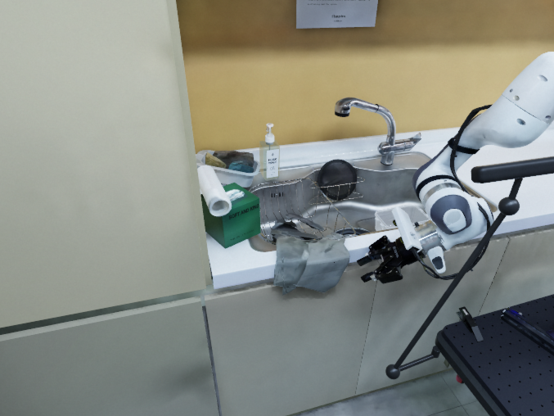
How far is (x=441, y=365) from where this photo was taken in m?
1.619

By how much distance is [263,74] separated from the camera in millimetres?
1402

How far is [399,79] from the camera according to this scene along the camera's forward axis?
1545 millimetres

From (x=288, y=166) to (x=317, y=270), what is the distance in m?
0.595

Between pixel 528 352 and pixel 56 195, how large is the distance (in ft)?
3.693

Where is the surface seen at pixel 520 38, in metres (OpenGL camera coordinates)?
(1.004, 0.700, -1.590)

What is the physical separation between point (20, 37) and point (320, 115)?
1061 mm

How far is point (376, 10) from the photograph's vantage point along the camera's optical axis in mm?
1385

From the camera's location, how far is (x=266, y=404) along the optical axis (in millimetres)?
1417

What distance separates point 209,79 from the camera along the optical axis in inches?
53.72

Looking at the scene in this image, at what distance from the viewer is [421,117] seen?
1.665 metres

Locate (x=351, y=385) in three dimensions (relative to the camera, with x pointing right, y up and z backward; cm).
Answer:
(29.1, -68.9, -150.7)

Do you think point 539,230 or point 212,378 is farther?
point 539,230

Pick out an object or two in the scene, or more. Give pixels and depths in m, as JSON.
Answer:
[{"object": "grey cloth", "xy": [320, 275], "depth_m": 1.077}, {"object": "clear soap bottle", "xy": [270, 168], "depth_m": 1.437}, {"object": "white paper towel roll", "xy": [208, 176], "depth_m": 1.094}, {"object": "silver faucet", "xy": [387, 146], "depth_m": 1.527}]

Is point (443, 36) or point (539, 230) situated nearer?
point (539, 230)

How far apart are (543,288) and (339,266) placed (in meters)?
0.999

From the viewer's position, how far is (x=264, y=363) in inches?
50.46

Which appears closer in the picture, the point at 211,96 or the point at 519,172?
the point at 519,172
